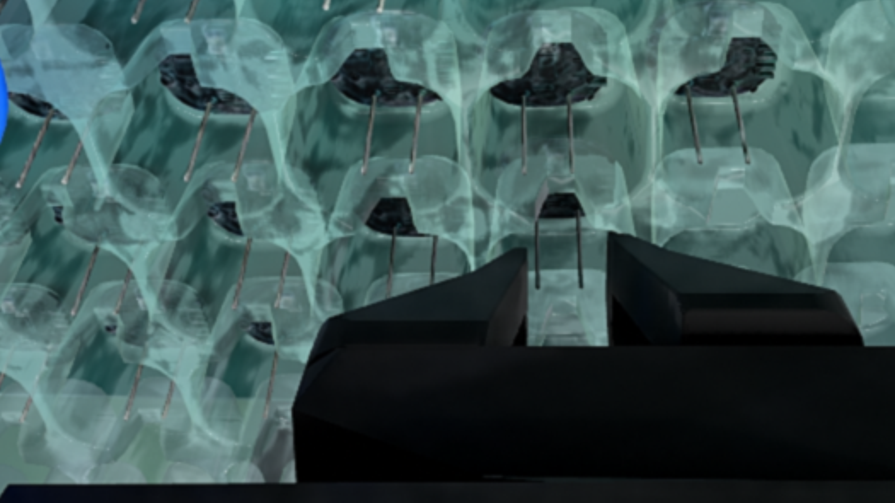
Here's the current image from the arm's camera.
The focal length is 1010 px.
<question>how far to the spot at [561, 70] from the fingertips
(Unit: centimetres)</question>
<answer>About 3.7 centimetres.</answer>
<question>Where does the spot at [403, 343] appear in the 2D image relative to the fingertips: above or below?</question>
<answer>In the 2D image, the spot at [403, 343] is below the fingertips.</answer>
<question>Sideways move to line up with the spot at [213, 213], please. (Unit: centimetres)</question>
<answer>About 7.1 centimetres to the left, I think.</answer>
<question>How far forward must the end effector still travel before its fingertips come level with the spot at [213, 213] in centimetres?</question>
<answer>Close to 1.9 centimetres.</answer>
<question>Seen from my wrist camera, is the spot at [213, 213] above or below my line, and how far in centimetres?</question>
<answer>Estimate: 0.3 centimetres up.</answer>
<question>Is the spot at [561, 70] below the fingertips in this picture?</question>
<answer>No.</answer>
